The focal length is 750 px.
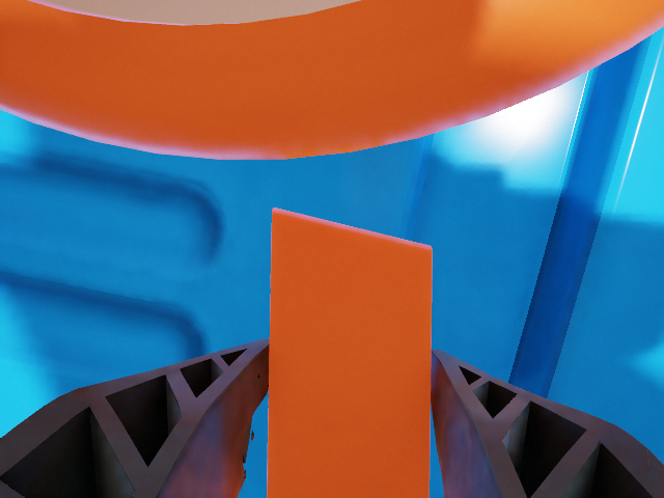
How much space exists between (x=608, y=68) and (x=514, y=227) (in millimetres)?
38

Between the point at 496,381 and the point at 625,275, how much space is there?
0.208 ft

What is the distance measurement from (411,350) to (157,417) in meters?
0.037

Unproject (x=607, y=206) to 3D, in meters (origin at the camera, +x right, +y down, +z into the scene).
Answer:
(0.054, -0.008, 0.147)

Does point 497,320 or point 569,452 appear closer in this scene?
point 569,452

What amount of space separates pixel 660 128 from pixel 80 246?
0.124 metres

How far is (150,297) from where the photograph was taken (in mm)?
171

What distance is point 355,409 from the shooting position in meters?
0.112

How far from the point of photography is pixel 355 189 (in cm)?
15.9

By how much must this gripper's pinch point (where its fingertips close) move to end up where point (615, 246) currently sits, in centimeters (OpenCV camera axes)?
(5.3, -1.7, 3.1)

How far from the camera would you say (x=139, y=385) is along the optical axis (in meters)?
0.088

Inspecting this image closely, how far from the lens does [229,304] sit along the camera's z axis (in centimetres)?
16.9

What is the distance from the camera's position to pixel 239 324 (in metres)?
0.170

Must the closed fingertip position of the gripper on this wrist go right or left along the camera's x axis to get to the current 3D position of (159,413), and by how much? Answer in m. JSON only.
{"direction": "left", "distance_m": 0.024}

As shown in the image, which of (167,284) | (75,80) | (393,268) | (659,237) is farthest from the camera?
(167,284)

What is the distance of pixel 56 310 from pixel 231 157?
0.127 metres

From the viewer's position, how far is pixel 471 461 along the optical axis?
0.265 feet

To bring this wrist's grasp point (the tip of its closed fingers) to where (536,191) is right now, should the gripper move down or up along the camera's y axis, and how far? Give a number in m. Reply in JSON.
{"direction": "up", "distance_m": 0.029}

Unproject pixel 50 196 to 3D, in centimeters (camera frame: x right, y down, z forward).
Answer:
(-6.4, -1.2, 17.0)

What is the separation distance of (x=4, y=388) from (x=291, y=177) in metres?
0.088

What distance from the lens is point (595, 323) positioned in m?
0.153

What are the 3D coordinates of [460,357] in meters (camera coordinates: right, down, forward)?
(0.030, 0.025, 0.174)

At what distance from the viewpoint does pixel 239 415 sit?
0.312 ft

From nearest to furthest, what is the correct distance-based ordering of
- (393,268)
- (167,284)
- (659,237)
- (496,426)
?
1. (496,426)
2. (393,268)
3. (659,237)
4. (167,284)

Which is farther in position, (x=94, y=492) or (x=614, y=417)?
(x=614, y=417)

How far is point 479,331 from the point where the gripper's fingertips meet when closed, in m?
0.062
